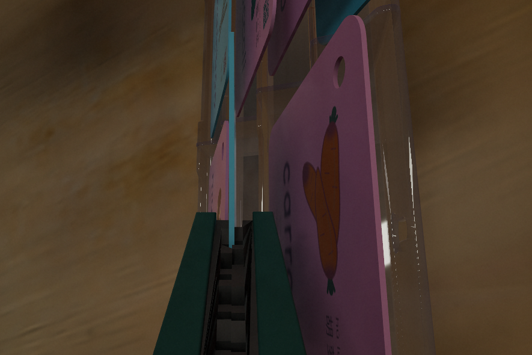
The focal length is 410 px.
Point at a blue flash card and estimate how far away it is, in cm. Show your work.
Location: (231, 41)
Edges: (232, 31), (232, 244)
Size in the image = 244 - 31 = 213 px
Real size ~ 4.4 cm
Depth = focal length * real size / size in the image = 410 * 4.4 / 213 = 8.5 cm
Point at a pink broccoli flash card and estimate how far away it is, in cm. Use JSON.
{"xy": [252, 5], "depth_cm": 14.9}
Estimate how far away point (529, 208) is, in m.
0.16
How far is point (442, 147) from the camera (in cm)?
18.0
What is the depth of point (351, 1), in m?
0.11
